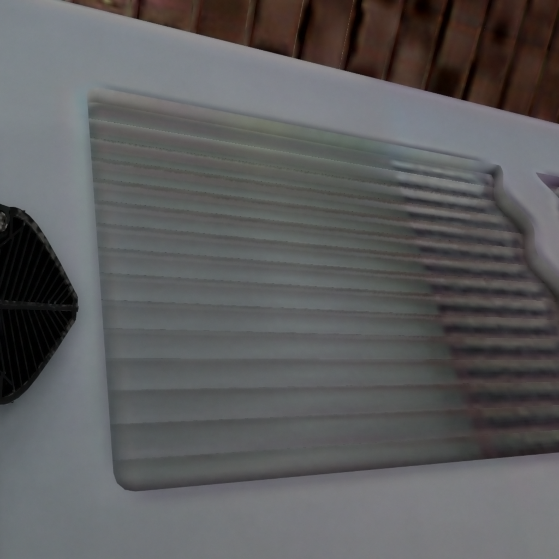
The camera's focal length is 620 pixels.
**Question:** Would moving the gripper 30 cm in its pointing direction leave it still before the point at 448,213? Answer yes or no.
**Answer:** no

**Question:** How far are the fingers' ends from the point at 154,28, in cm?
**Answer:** 19.1 cm

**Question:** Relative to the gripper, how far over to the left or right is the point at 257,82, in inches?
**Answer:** 1.9 in to the right

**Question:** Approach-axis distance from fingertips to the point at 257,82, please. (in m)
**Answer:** 0.139 m

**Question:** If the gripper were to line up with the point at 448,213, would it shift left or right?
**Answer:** right

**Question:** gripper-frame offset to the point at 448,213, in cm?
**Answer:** 15.2 cm to the right / 5.6 cm up / 17.2 cm forward

